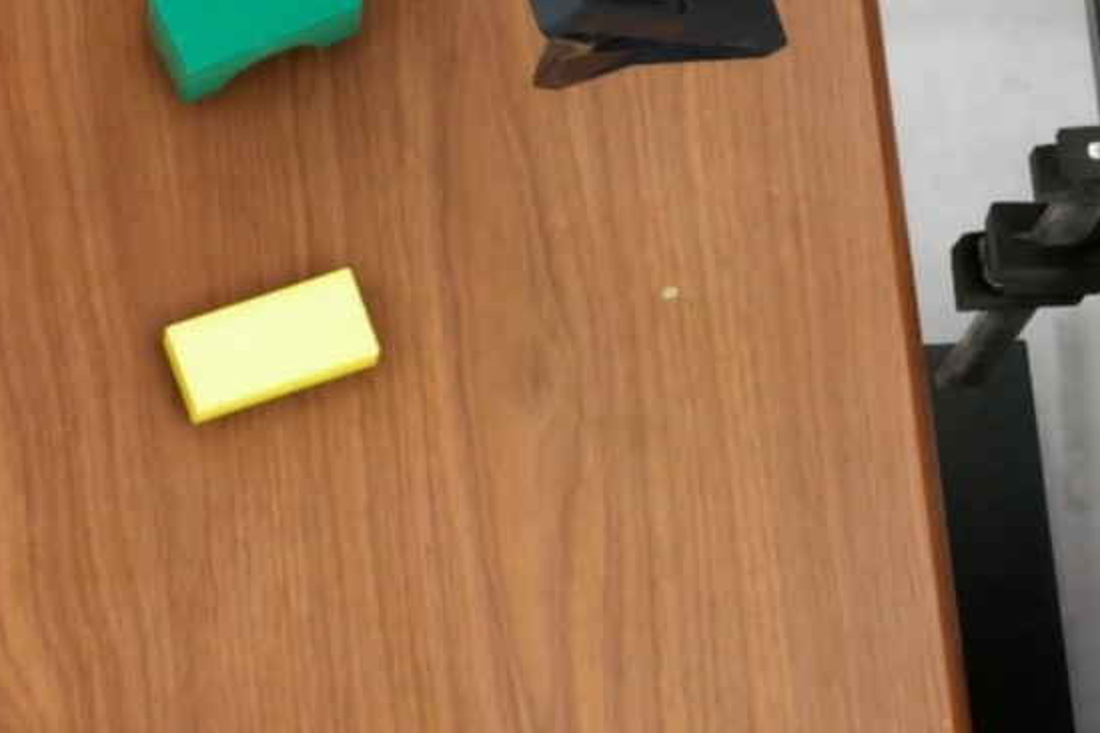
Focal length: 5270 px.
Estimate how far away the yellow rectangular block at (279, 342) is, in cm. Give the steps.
True span ≈ 6.1 cm
Opposite edges: (176, 377), (366, 314)
Span in the image = √((366 - 176)² + (377 - 314)²) = 200 px
Depth = focal length × true span / span in the image = 5270 × 6.1 / 200 = 160.7 cm
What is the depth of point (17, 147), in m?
1.635
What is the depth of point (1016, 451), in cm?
238.1
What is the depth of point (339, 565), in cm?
160.1
